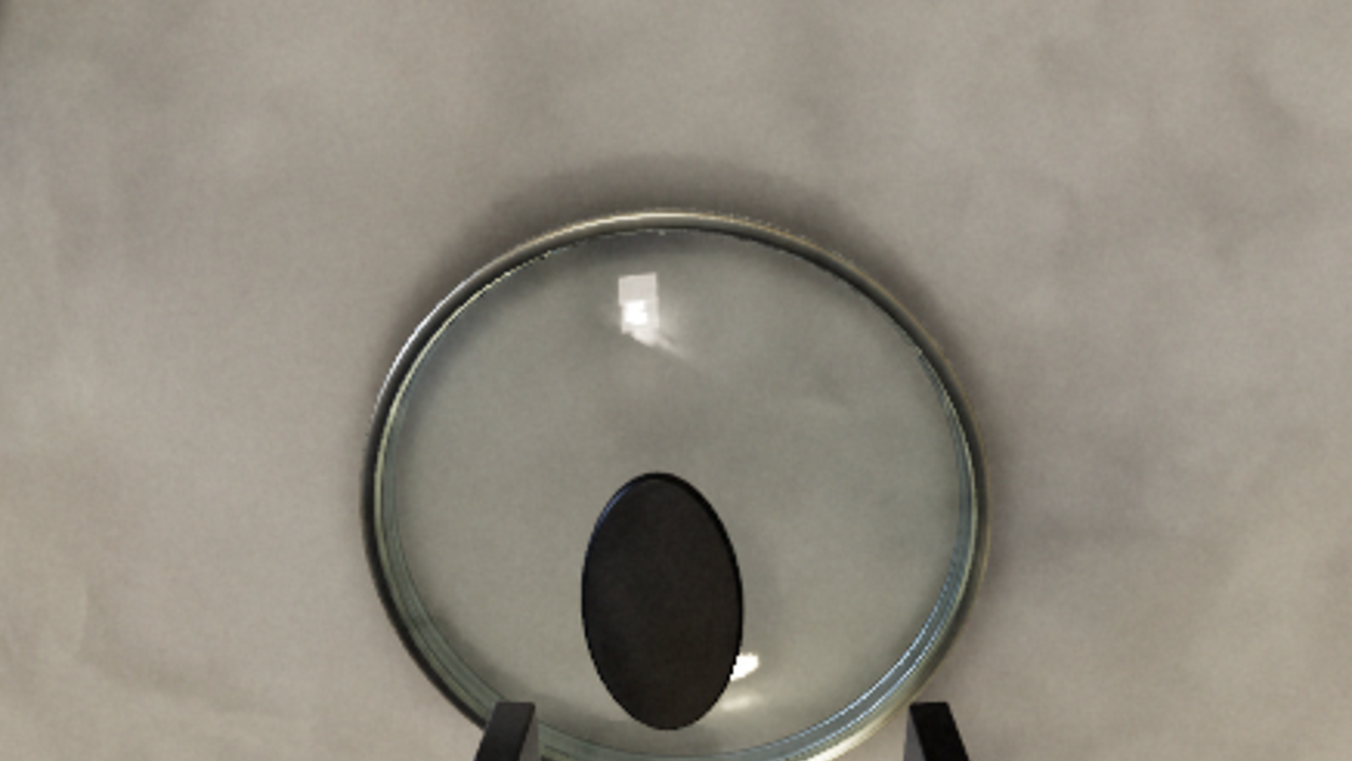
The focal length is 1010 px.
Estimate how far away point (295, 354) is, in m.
0.262
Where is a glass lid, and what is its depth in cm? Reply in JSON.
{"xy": [787, 453], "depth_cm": 23.6}
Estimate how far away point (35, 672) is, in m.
0.277
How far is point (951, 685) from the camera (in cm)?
27.3
